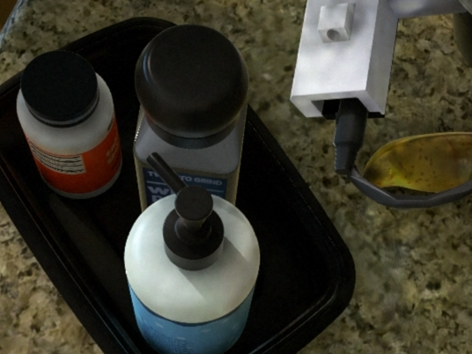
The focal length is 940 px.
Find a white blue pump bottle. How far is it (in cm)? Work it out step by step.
Location: (222, 296)
Opposite edges: (126, 277), (256, 280)
Size in the image = √((256 − 126)² + (280 − 277)²) = 130 px
Real size ≈ 6.2 cm
Depth = focal length × real size ÷ size in the image = 940 × 6.2 ÷ 130 = 44.8 cm
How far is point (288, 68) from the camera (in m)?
0.634
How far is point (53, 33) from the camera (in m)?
0.616
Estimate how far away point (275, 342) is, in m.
0.534
